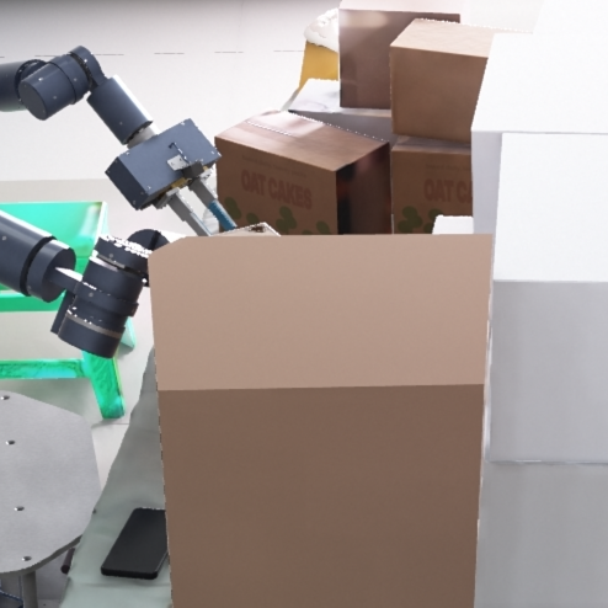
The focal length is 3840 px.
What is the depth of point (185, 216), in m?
5.44
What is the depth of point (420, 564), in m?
4.42
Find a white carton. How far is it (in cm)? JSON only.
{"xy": [584, 340], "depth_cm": 466.8}
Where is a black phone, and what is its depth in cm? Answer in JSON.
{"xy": [138, 559], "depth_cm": 497.8}
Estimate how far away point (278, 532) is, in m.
4.40
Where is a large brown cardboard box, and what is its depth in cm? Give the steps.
Position in the image: (291, 494)
Edges: (159, 420), (484, 420)
Span in pixels = 484 − 159 = 325 px
Real span ≈ 36.6 cm
Distance = focal length × real span ÷ span in pixels = 3840 × 36.6 ÷ 325 = 432.4 cm
